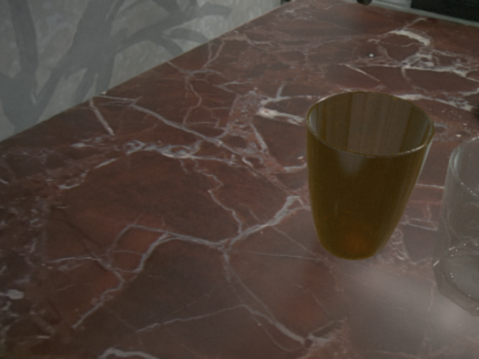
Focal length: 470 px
Q: The dark amber glass at [363, 175] length? Measure in centimeters.
A: 11.1 cm
Q: Please work out how wide the dark amber glass at [363, 175] is. Measure in centimeters.
A: 6.8 cm
